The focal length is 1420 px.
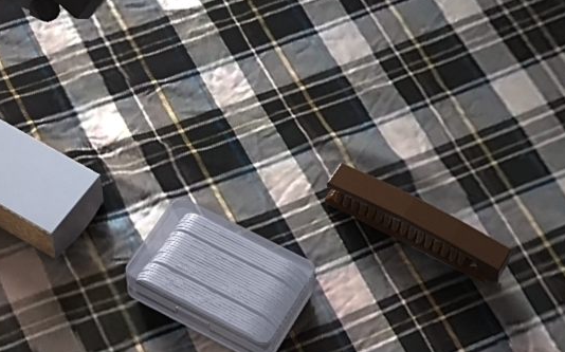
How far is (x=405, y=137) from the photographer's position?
74.0 centimetres

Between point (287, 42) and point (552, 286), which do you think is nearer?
point (552, 286)

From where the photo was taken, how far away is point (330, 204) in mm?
714

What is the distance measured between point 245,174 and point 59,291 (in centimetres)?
11.2

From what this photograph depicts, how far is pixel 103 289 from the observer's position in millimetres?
684

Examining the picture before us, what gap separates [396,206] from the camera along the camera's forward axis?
68.7cm

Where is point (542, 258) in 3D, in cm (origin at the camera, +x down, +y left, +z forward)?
(4.1, -12.9, 70.4)

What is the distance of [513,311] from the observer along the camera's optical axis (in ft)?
2.255

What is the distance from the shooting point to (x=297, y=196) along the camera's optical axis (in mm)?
718

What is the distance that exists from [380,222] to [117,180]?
134mm

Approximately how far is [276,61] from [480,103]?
111mm

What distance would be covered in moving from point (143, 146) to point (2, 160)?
7.5 centimetres

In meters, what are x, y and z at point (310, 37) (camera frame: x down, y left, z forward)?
(-0.075, -0.015, 0.773)

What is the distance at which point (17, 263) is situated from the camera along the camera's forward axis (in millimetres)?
689

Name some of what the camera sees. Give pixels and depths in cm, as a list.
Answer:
- translucent ribbed box (235, 271): 66.8 cm
- brown comb (439, 237): 68.0 cm

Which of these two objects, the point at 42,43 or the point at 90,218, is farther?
the point at 42,43

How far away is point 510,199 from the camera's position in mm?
723

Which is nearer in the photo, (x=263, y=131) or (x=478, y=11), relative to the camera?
(x=263, y=131)
